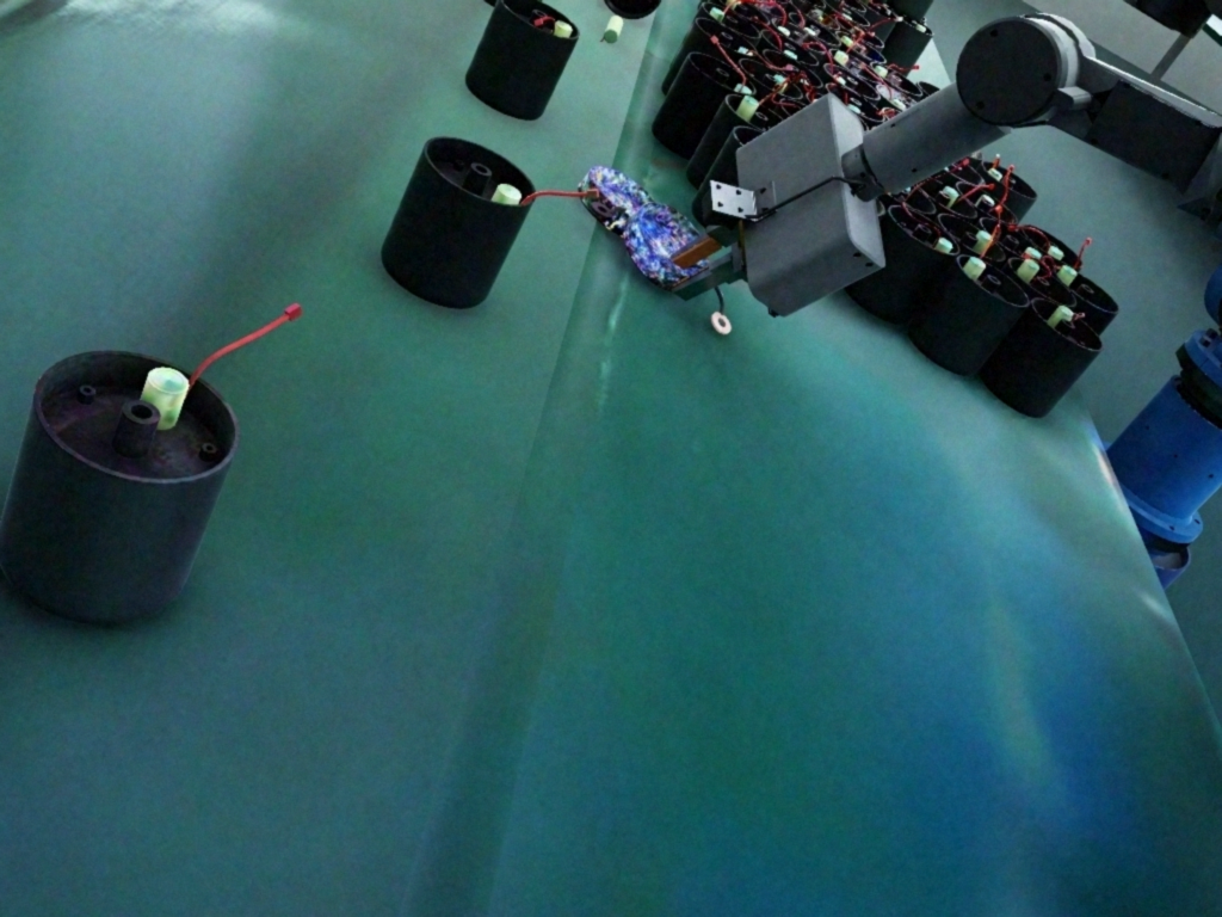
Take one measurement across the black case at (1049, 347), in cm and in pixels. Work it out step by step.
Actual span ≈ 9.8 cm
Edges: (1007, 404), (1076, 312)
Span in the image = sqrt((1076 - 1007)^2 + (404 - 312)^2) = 115 px
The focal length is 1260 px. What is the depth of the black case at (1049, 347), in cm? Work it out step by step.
Distance = focal length * actual span / span in the image = 1260 * 9.8 / 115 = 107.4 cm
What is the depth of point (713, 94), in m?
1.182
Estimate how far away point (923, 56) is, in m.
2.157
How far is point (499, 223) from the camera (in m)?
0.763
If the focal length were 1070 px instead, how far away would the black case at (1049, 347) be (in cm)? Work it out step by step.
Distance = focal length * actual span / span in the image = 1070 * 9.8 / 115 = 91.2 cm
